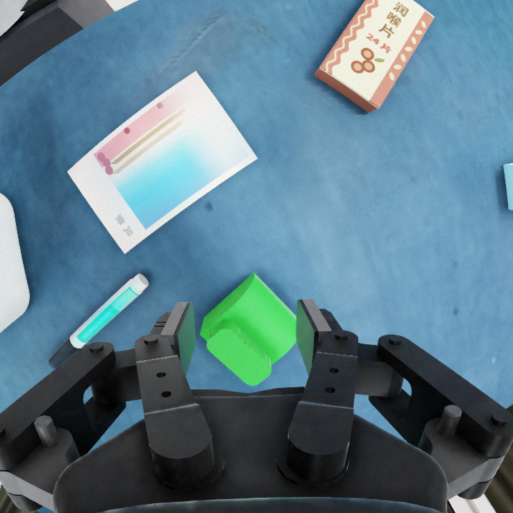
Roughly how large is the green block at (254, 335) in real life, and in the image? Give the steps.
Physical size ≈ 7.1 cm
Edge pixels: (221, 301), (278, 360)
Apparent size = √((278 − 221)² + (360 − 301)²) = 82 px
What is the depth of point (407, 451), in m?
0.06
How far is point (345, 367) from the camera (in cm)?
8.5
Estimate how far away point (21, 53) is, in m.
0.27
